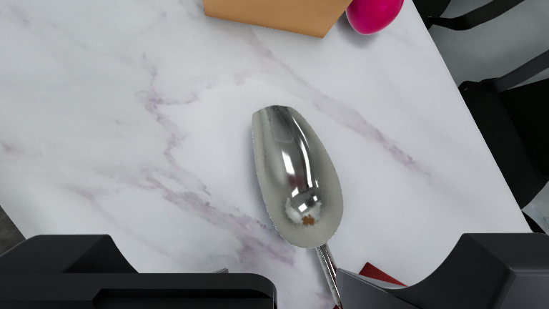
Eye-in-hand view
I need to know: is the surface at column 369, row 234 nearer the camera than the surface at column 234, row 196 is? Answer: no
What is the true 3D distance from the surface at column 234, row 196 to the shiny metal scoop at column 289, row 187? Answer: About 78mm, straight-line.
Compute the norm of the vector from the surface at column 369, row 234 to the surface at column 32, row 76. Answer: The distance is about 488mm.
Which is nearest the camera out of the surface at column 363, row 244 and the surface at column 77, row 38? Answer: That would be the surface at column 77, row 38.
Now find how far the surface at column 77, row 38 is from the surface at column 315, row 280. Answer: Close to 444mm.
How much distance separates the camera from the shiny metal scoop at column 289, row 187? Answer: The depth is 301mm.
